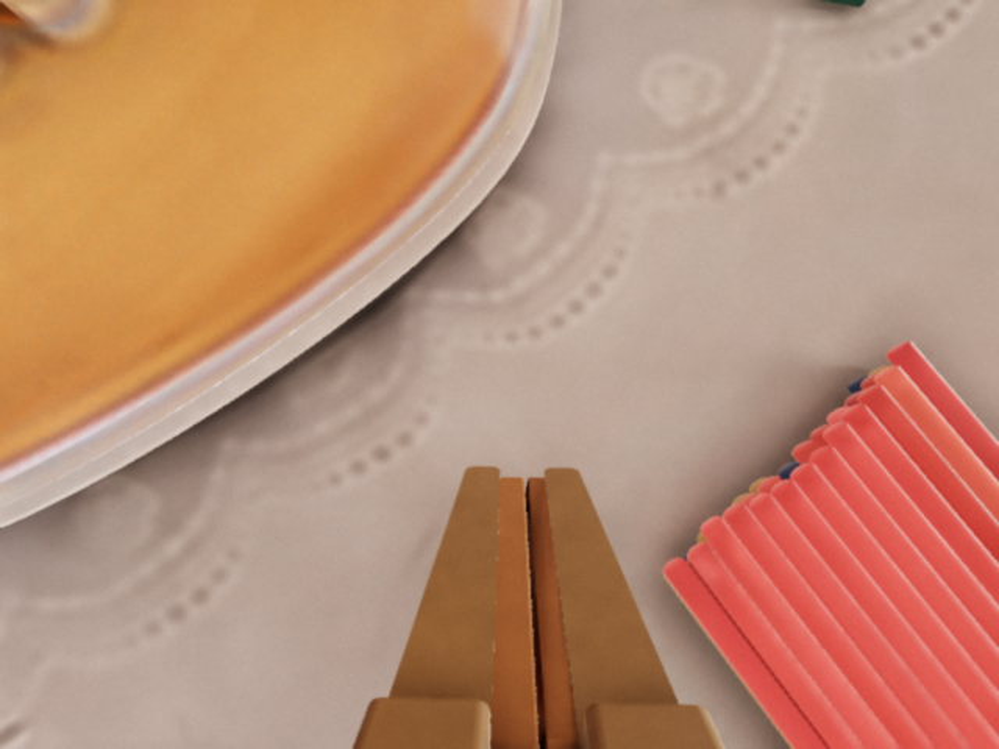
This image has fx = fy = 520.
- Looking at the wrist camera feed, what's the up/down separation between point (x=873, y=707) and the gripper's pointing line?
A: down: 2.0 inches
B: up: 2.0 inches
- A: down: 2.0 inches
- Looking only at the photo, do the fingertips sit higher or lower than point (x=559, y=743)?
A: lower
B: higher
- B: higher
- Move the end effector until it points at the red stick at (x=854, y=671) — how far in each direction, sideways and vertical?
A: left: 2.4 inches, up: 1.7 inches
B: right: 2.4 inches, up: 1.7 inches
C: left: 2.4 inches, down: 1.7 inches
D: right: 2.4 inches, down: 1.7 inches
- D: right: 2.4 inches, down: 1.7 inches
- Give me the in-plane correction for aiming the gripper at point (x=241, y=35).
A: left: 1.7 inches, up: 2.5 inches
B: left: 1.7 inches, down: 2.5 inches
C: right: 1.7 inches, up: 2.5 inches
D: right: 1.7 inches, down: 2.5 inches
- A: left: 1.7 inches, up: 2.5 inches
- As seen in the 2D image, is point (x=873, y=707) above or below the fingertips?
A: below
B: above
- A: below
